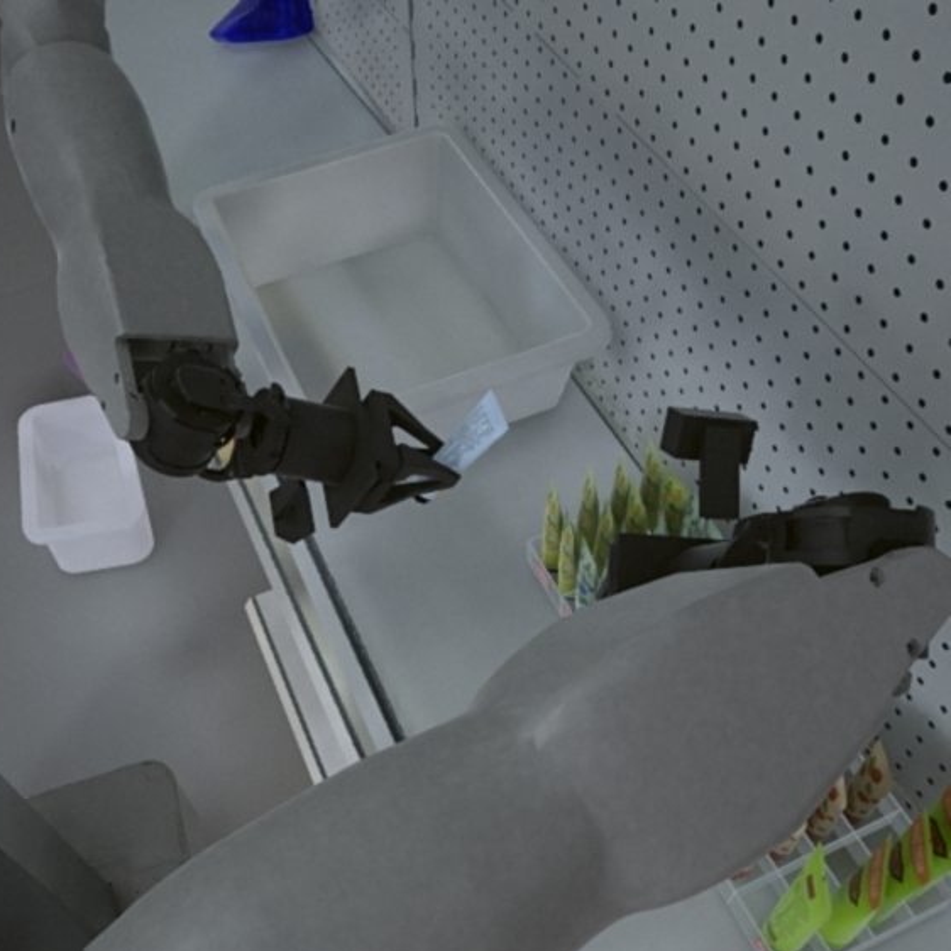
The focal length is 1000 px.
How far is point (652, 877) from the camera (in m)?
0.333
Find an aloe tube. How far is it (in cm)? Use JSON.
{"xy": [850, 904], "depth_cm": 66.6}
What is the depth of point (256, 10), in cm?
154.3
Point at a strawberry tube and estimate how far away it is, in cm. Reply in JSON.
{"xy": [862, 806], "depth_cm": 74.7}
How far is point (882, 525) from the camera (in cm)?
38.6
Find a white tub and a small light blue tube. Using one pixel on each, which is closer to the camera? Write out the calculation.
White tub: pixel (102, 484), depth ≈ 240.2 cm
Small light blue tube: pixel (474, 439), depth ≈ 75.6 cm
Comparison: 75.6 < 240.2
Closer: small light blue tube
